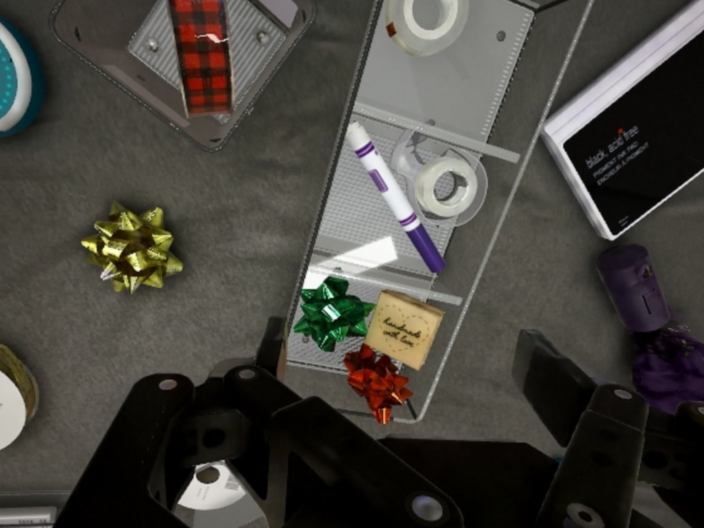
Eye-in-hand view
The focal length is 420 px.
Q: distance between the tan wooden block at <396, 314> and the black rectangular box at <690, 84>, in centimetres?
28.9 cm
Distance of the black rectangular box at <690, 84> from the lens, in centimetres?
33.6 cm
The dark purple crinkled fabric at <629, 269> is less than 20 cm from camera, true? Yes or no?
No
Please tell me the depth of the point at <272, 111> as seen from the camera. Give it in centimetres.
30.3 cm
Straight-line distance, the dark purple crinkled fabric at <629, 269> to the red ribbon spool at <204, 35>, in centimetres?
35.8 cm
